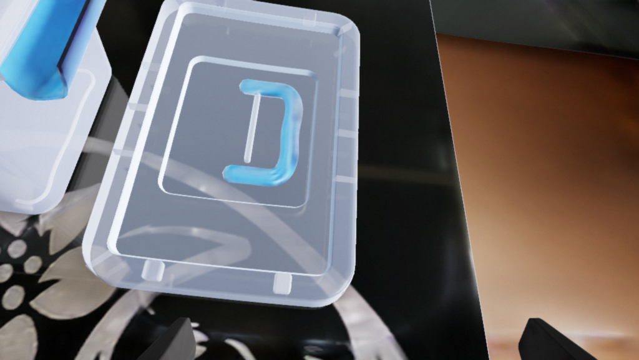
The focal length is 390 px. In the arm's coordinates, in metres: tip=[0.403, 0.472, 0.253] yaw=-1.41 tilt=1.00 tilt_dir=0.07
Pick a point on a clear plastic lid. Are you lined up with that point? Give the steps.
Clear plastic lid: pixel (216, 217)
Spot straight below the gripper: (301, 352)
Gap right in the image ≈ -0.067 m
Gap up in the image ≈ 0.093 m
Image right, in the arm's axes = (cos(yaw), sin(yaw)) = (cos(-1.41), sin(-1.41)) = (0.160, -0.987)
Image up, in the arm's axes = (-sin(yaw), cos(yaw)) = (0.987, 0.160)
Move = gap right × image right + gap up × image up = -0.067 × (0.160, -0.987) + 0.093 × (0.987, 0.160) = (0.081, 0.081) m
Target = tip + move = (0.403, 0.472) + (0.081, 0.081) = (0.484, 0.553) m
Distance to move = √(0.081² + 0.081²) = 0.115 m
Lined up (within 0.02 m)? 0.115 ≥ 0.02, so no
